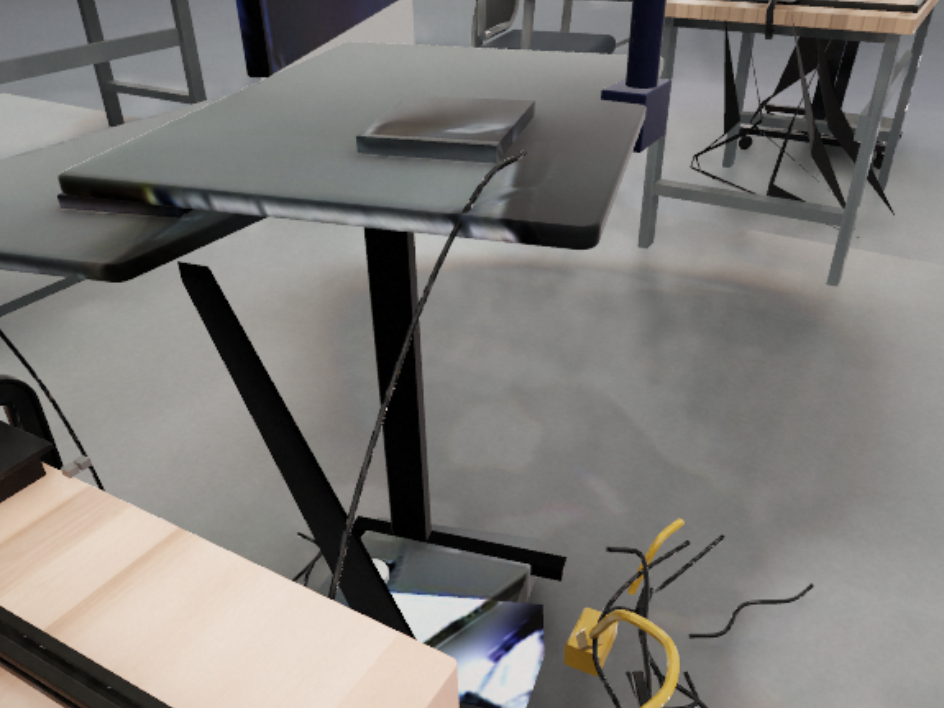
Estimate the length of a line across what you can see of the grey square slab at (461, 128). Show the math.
Actual span ≈ 13.6 cm
Edges: (371, 124), (521, 132)
Span in the image = sqrt((521 - 371)^2 + (132 - 124)^2) = 150 px
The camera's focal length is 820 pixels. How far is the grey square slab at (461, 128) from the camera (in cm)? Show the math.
Distance = focal length * actual span / span in the image = 820 * 13.6 / 150 = 74.3 cm
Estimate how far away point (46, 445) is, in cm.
56.7
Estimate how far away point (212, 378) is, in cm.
224.2
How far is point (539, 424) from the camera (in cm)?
205.6
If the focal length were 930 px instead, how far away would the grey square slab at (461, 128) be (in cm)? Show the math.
Distance = focal length * actual span / span in the image = 930 * 13.6 / 150 = 84.3 cm
